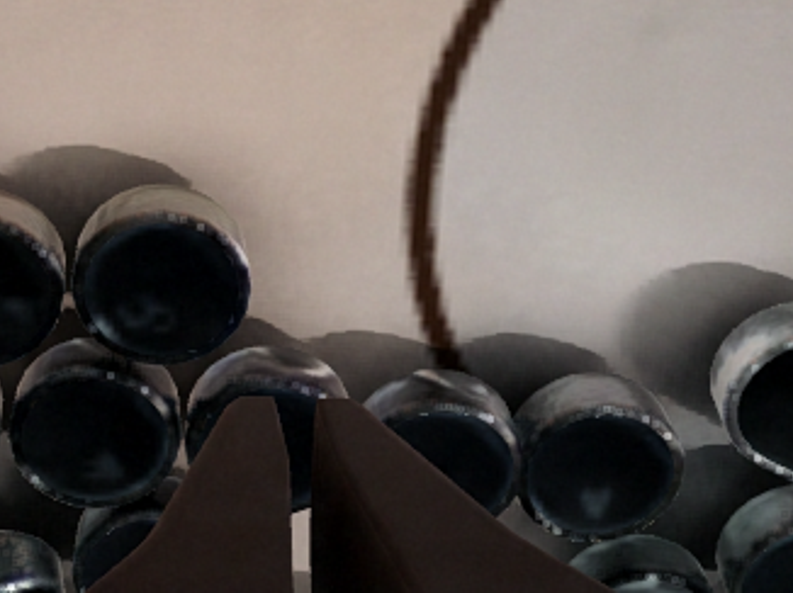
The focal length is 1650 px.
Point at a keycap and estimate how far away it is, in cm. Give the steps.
Location: (619, 458)
Opposite edges: (596, 372), (602, 541)
Apparent span = √((602 − 596)² + (541 − 372)²) = 169 px
Actual span ≈ 1.7 cm
Depth = focal length × actual span / apparent span = 1650 × 1.7 / 169 = 16.6 cm
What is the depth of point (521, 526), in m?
0.177
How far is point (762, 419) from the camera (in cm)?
15.9
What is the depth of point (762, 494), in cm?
17.0
